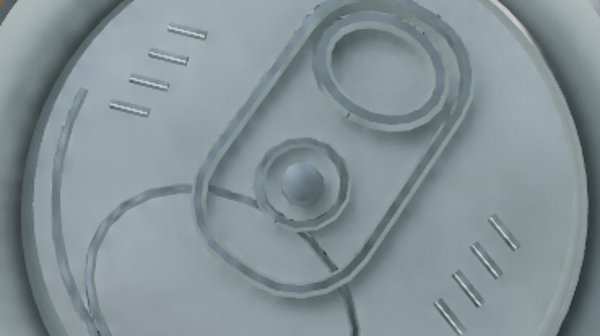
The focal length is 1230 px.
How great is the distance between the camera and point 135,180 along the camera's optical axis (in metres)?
0.096

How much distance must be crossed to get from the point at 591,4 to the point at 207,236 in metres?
0.034

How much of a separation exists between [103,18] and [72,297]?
0.079 feet

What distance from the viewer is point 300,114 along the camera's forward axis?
0.097 m

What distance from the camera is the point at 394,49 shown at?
0.098 m

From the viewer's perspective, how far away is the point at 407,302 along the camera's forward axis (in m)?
0.093

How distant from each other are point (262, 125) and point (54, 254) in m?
0.019

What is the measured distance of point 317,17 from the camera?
98 mm

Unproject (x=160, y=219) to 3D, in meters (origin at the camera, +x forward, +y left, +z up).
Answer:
(0.096, 0.011, -0.004)

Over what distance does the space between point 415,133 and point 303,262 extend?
0.044ft

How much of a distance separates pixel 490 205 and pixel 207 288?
0.023m

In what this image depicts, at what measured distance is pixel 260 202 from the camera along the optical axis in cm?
9.4

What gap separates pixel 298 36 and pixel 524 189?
0.85 inches

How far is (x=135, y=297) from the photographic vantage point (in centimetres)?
9.4

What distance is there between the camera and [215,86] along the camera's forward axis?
0.322 ft

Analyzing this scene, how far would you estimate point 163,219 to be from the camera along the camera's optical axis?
96mm

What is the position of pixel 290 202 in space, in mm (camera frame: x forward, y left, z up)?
(95, 1, -3)

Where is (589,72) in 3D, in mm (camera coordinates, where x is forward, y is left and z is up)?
(97, -23, 8)
